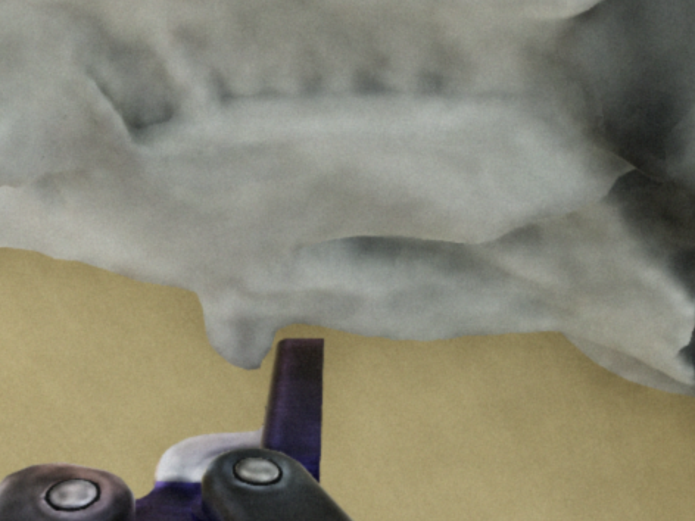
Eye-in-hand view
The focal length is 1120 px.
| point x=619, y=193 depth estimate | 11 centimeters |
| distance from camera to point x=410, y=28 | 10 centimeters |
| point x=128, y=46 depth estimate | 11 centimeters |
| point x=598, y=190 camera depth | 11 centimeters |
| closest between point x=676, y=492 and point x=439, y=15 | point x=439, y=15 |
| depth of point x=127, y=53 | 11 centimeters |
